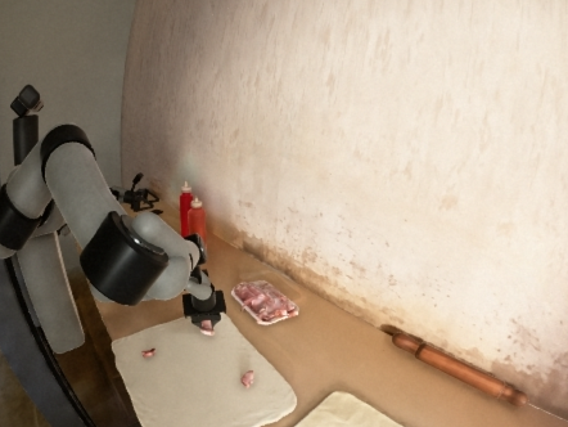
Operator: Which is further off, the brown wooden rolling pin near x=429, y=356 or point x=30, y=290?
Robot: The brown wooden rolling pin near x=429, y=356.
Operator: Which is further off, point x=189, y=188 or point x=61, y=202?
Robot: Point x=189, y=188.
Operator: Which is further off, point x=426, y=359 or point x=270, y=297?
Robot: Point x=270, y=297.
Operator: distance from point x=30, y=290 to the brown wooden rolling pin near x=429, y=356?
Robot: Approximately 36.7 in.
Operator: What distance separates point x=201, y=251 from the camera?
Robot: Approximately 21.8 in.
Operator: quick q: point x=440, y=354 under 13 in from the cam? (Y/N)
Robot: N.
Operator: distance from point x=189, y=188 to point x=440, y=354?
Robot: Approximately 42.4 in.
